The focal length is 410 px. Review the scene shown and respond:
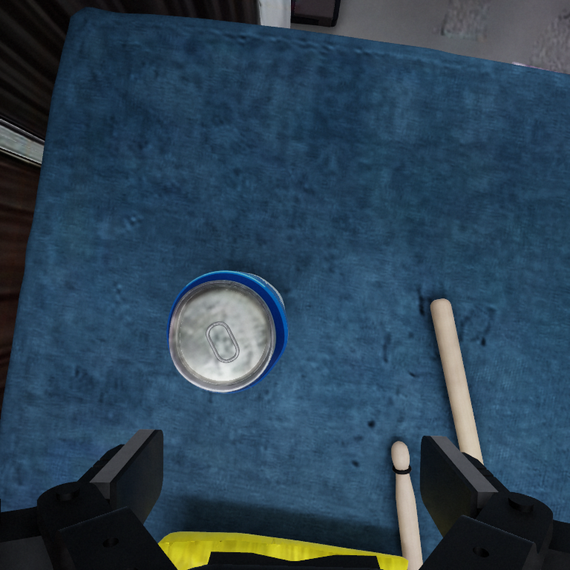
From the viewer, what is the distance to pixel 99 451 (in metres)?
0.325

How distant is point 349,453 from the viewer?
32.2 centimetres

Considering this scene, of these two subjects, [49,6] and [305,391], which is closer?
[305,391]

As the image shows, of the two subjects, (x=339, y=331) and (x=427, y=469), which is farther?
(x=339, y=331)

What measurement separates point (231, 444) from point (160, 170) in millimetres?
220

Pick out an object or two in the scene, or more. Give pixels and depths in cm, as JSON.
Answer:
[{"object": "wooden drumstick", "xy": [458, 387], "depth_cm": 30.5}]

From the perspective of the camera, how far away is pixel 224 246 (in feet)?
1.050

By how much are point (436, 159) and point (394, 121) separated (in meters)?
0.043

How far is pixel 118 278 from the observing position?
0.322 meters

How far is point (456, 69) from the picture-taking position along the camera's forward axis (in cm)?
31.4

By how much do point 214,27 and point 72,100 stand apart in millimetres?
122

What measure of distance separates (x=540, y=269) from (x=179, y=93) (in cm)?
30.8

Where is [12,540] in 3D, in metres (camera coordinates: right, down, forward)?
(-0.056, 0.052, 0.084)

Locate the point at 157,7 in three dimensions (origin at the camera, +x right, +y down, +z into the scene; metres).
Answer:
(-0.174, -0.378, 0.564)

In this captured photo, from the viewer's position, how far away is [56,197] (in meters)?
0.321

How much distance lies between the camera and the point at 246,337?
0.211 metres

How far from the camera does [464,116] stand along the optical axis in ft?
1.033
